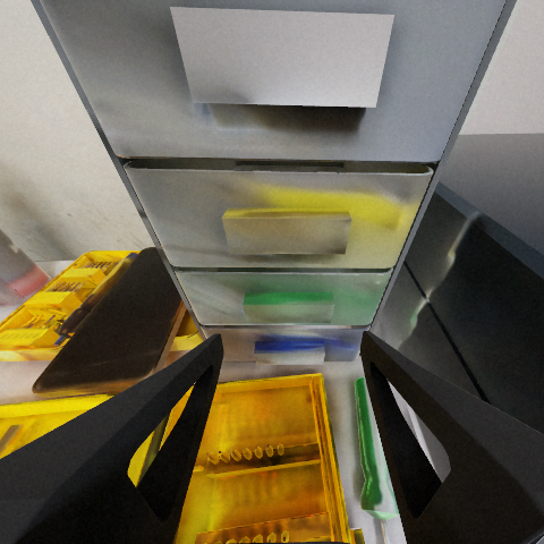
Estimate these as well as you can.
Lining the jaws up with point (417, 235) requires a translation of 8.8cm to the right and 3.8cm up.
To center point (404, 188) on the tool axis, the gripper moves 4.8cm to the right and 7.4cm up.
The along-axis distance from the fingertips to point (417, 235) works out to 6.2cm.
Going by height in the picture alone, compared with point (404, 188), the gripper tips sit lower.
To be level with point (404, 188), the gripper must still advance 1.1cm.
